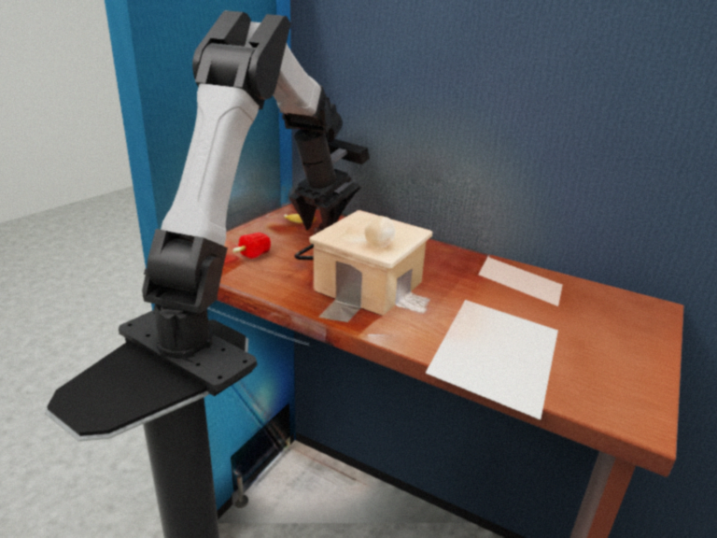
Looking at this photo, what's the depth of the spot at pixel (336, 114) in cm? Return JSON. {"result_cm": 103.9}
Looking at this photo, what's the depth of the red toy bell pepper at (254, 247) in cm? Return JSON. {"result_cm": 98.6}
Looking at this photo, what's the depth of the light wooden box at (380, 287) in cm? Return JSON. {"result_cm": 82.9}
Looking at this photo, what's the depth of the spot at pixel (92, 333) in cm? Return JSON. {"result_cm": 211.0}
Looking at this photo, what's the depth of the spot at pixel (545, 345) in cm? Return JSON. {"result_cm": 79.1}
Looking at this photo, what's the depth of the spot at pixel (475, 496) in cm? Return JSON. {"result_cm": 135.6}
